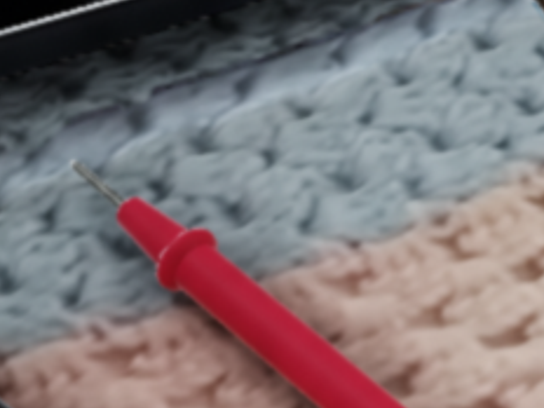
the spot at [153, 45] further from lens than the red meter test probe at [214, 275]
Reply YES or NO.
YES
40 centimetres: is the spot at [453, 36] farther than that from the camera? Reply YES or NO.
NO
what's the real distance the red meter test probe at [214, 275] to the spot at [317, 94]
(Unit: centimetres) Answer in a sentence.
The vector from the red meter test probe at [214, 275] to the spot at [317, 94] has a length of 5.0 centimetres.
What's the distance to the spot at [83, 45] from the camera position in centimetres? Answer in a sentence.
In camera coordinates, the spot at [83, 45] has a depth of 18.6 centimetres.
